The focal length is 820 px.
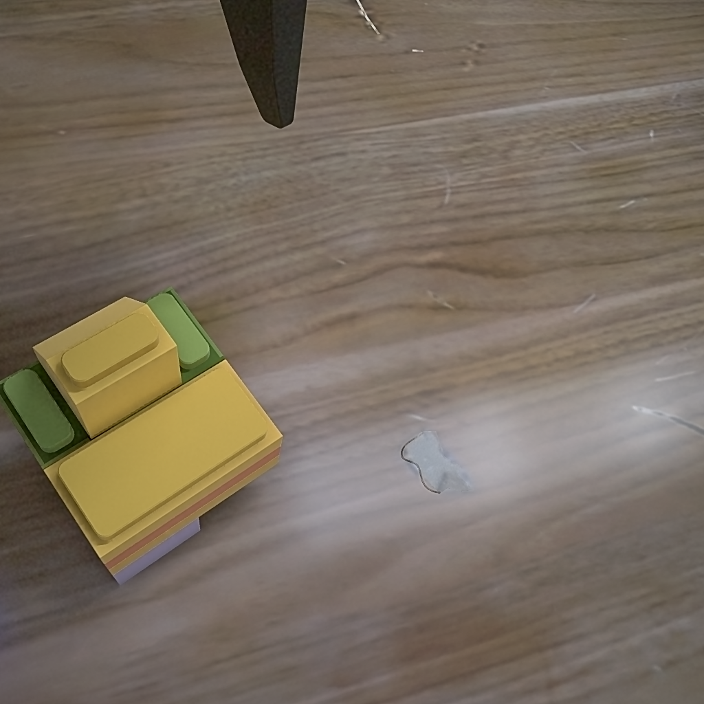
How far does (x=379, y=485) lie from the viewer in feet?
0.994

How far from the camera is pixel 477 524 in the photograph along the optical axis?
0.302 metres

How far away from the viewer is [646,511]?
31.3cm

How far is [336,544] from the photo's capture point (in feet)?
0.957

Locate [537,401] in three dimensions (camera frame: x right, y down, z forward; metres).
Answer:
(0.074, 0.020, 0.326)

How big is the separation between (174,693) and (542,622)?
12.8 cm

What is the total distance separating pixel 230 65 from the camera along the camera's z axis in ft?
1.239

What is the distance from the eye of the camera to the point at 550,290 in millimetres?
349

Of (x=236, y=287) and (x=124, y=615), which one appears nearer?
(x=124, y=615)

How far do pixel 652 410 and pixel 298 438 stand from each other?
0.145 metres

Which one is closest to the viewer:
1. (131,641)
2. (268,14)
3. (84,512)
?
(268,14)

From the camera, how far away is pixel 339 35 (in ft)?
1.295

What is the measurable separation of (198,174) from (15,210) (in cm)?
7.5

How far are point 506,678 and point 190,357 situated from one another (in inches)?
6.01

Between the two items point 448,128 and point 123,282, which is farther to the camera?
point 448,128

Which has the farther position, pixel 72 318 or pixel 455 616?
pixel 72 318

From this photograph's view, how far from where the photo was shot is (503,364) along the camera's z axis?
0.331 metres

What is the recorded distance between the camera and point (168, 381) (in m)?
0.249

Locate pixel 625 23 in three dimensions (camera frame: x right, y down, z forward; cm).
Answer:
(14.2, -17.0, 42.5)

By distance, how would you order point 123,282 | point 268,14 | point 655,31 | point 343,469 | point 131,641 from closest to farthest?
1. point 268,14
2. point 131,641
3. point 343,469
4. point 123,282
5. point 655,31

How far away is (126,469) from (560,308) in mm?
195

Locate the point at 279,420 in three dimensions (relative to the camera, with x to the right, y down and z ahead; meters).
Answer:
(-0.027, 0.026, 0.308)

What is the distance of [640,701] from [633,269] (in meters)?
0.177
